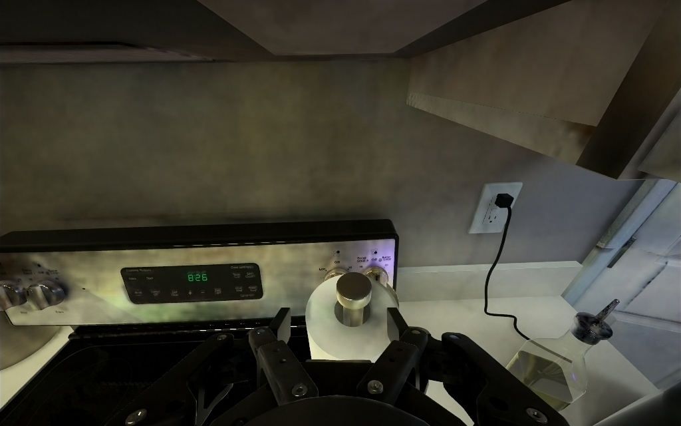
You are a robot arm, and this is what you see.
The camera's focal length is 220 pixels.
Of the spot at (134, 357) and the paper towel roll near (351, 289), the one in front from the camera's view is the paper towel roll near (351, 289).
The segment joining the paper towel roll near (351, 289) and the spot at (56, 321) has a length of 59 cm.
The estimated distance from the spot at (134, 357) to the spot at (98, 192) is 36 cm.
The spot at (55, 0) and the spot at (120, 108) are 36 cm apart.
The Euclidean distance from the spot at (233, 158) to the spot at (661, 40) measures 45 cm.
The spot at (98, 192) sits 43 cm from the camera.
